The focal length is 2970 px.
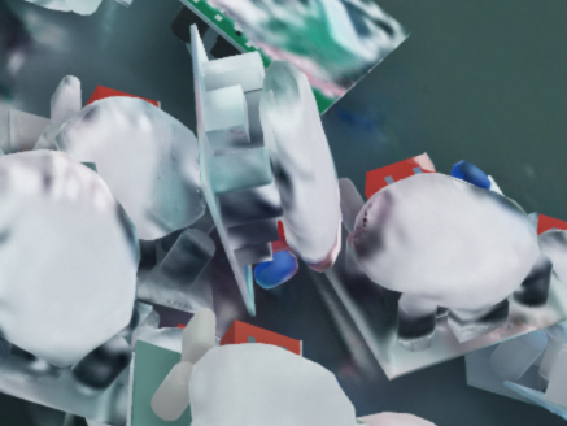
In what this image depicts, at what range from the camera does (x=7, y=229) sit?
544mm

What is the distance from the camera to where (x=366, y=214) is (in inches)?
24.65

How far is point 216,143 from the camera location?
60.6cm

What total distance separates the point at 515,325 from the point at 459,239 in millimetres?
24

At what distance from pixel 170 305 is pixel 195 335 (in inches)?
1.96

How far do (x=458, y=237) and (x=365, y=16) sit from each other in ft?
0.24

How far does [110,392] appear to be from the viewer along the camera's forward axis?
0.56m

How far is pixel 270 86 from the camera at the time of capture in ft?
1.98

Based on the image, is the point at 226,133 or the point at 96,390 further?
the point at 226,133

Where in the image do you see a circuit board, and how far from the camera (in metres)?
(401, 255), 0.617 metres

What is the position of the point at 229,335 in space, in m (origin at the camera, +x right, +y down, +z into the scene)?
(-0.010, 0.024, 0.571)

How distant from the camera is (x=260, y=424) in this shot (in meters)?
0.55

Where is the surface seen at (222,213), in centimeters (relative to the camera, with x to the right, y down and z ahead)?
(-1.2, 0.0, 60.4)

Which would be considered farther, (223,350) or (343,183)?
(343,183)

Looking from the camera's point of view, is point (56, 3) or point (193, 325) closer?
point (193, 325)

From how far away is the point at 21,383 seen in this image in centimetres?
55.3

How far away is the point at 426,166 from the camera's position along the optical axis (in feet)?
2.11

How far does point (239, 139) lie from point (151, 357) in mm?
58
